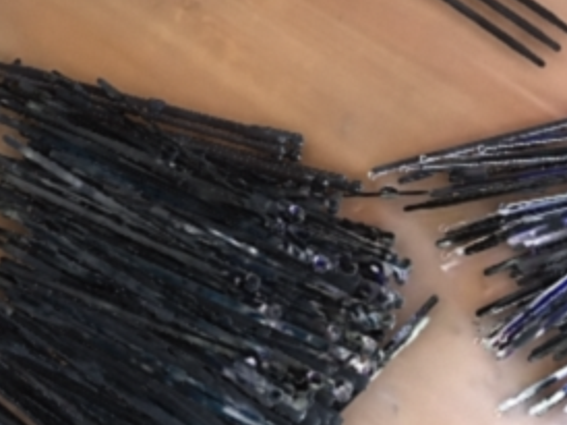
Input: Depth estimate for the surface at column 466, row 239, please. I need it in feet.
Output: approximately 4 ft
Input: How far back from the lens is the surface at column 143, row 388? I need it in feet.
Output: approximately 4 ft
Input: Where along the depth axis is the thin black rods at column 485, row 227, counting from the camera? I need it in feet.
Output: approximately 4 ft
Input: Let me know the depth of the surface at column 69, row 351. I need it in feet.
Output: approximately 4 ft
